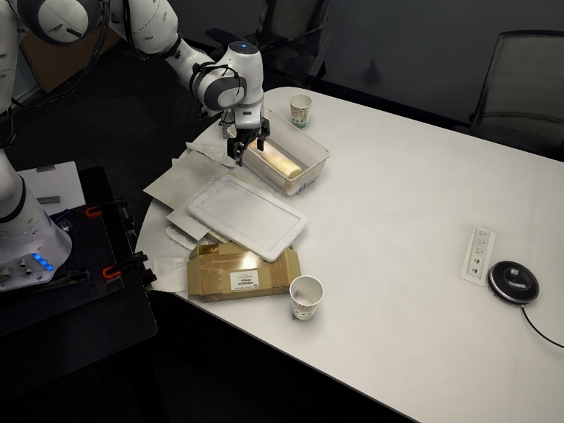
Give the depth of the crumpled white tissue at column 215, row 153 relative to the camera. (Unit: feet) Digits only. 4.8
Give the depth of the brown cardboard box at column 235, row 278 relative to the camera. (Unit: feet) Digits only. 3.7
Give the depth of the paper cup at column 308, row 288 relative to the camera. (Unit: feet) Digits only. 3.7
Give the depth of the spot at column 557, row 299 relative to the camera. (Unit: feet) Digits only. 3.9
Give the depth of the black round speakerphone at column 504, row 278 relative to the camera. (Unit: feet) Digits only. 3.9
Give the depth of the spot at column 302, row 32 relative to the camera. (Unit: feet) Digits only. 6.7
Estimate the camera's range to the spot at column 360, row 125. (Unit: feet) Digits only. 5.4
